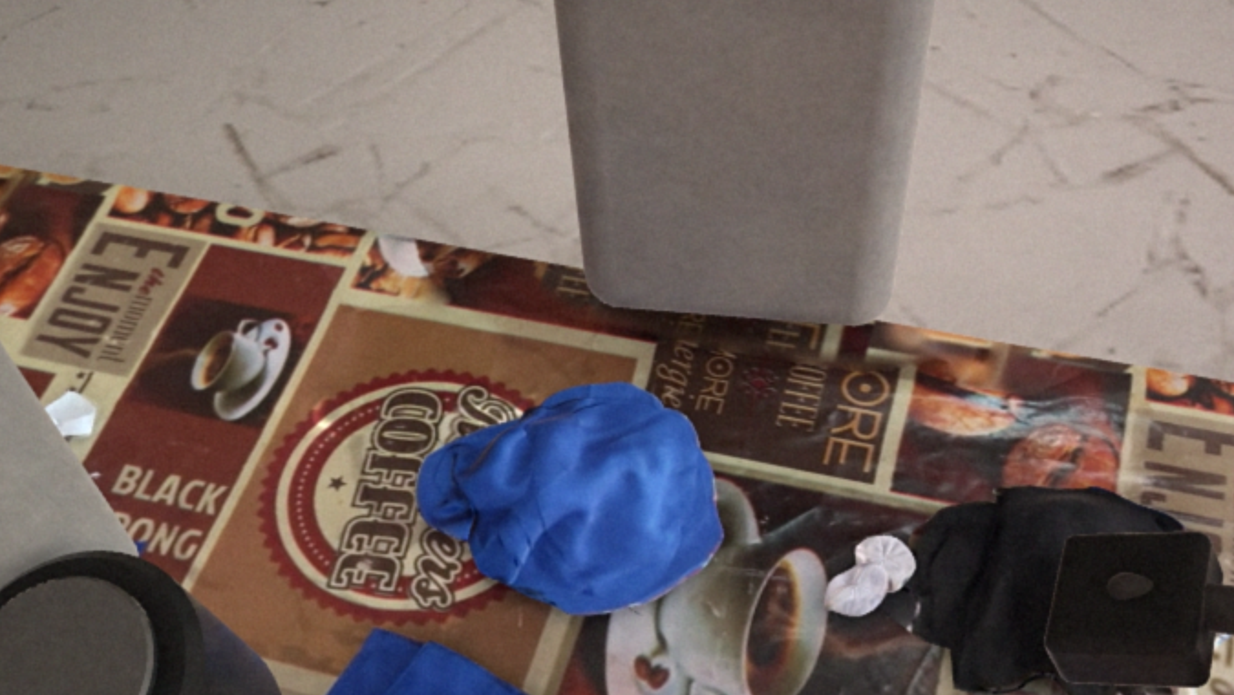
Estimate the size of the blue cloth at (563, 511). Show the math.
Real span ~ 13.4 cm
Opposite edges: (470, 532), (714, 478)
Apparent span = sqrt((714 - 470)**2 + (532 - 478)**2) = 250 px
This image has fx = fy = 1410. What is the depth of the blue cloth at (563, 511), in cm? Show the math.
Distance from the camera = focal length * real span / apparent span = 1410 * 13.4 / 250 = 75.6 cm
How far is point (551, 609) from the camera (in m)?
0.72
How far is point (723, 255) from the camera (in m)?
0.73
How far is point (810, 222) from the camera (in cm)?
70.4
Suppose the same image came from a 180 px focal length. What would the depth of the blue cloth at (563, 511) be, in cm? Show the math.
Distance from the camera = focal length * real span / apparent span = 180 * 13.4 / 250 = 9.6 cm
